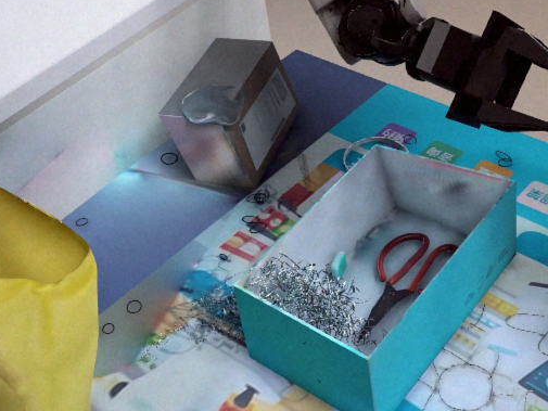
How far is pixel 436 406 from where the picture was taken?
0.795 meters

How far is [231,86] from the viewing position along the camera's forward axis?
1.037m

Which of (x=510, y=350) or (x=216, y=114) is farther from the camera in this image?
(x=216, y=114)

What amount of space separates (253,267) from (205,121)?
0.801ft

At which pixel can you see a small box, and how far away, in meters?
(270,111), 1.100 meters

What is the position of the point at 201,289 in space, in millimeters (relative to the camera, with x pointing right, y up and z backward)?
(-83, -95, -951)

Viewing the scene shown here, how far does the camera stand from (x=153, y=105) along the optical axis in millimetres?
1131

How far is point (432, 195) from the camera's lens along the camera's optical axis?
943 mm

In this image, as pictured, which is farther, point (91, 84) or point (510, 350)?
point (91, 84)

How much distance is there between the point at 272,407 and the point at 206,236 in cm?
26.3

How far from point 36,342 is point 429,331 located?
1.186 ft

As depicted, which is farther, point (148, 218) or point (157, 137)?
point (157, 137)

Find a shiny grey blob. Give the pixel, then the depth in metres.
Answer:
(209, 95), 1.021 metres

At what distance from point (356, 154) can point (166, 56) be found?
288mm

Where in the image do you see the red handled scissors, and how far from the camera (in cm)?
[378,309], 87.4 cm

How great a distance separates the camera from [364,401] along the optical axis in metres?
0.760

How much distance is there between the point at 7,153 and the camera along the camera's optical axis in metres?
0.972

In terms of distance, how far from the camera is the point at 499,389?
2.619ft

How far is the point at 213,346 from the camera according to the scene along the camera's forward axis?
2.910 feet

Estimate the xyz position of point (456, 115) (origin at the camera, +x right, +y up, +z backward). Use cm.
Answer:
(16.4, 8.1, -74.4)
